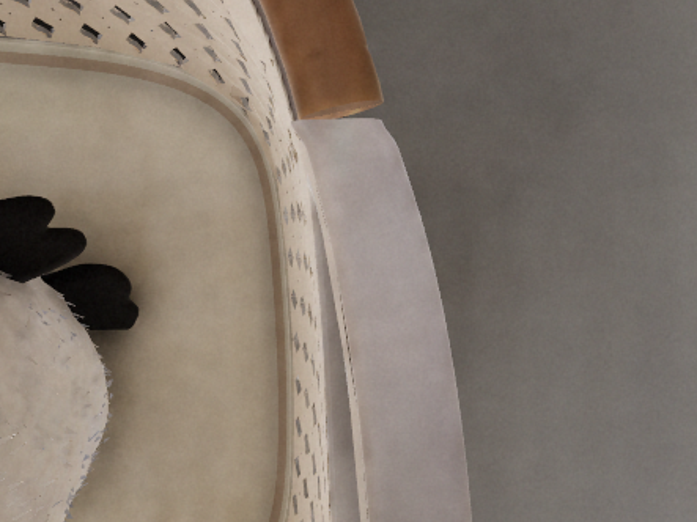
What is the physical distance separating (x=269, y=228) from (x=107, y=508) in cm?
9.9

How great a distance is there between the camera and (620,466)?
0.751 ft

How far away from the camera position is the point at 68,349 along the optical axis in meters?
0.17

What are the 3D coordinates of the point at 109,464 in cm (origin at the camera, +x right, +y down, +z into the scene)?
(-7.2, 6.2, 23.1)

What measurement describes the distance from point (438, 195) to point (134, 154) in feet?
0.30

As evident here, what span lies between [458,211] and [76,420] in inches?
4.74

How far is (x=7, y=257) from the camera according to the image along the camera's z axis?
15.9 centimetres

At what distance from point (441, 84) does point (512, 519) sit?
14.0 cm

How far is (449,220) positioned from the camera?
22.7cm

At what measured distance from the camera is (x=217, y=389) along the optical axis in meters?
0.23

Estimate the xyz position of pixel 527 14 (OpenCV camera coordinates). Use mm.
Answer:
(54, -74, 219)

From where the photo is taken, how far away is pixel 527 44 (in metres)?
0.22

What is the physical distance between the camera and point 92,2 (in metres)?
0.19

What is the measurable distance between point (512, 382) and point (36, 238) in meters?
0.14

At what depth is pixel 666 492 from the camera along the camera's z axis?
0.23 m

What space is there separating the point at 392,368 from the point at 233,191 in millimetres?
165

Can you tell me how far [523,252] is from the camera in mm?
225

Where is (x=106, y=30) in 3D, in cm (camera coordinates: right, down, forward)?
(-6.3, -6.1, 20.4)
